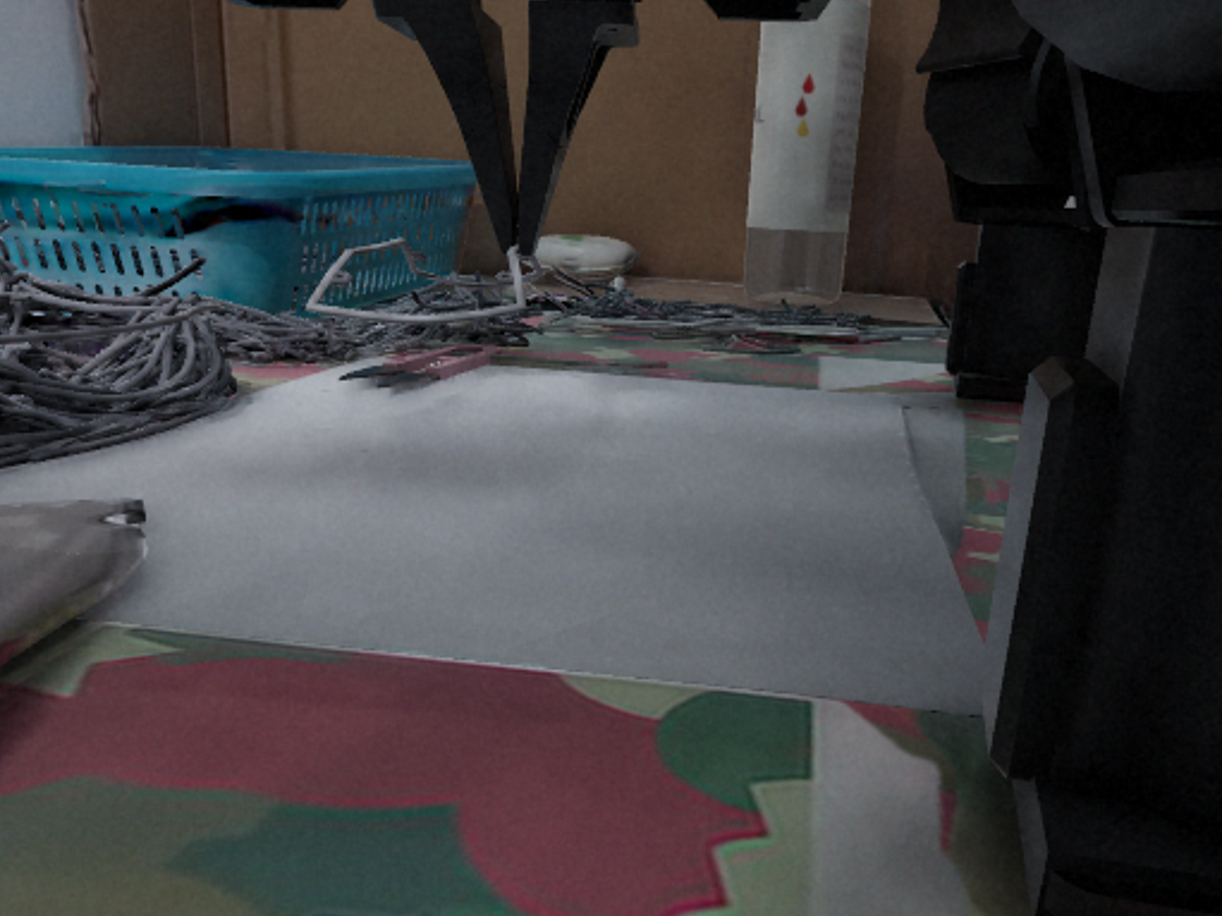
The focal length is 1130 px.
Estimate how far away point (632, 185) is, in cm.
74.9
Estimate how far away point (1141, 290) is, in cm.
10.1
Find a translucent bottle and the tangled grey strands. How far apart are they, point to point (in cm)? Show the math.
Translucent bottle: at (823, 75), depth ≈ 64.2 cm
Tangled grey strands: at (632, 307), depth ≈ 59.9 cm
Gap across the image ≈ 17.9 cm
Depth gap = 64.2 − 59.9 = 4.3 cm
Straight-line distance = √(gap across the image² + depth gap²) = √(17.9² + 4.3²) = 18.4 cm
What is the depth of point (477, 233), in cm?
77.4
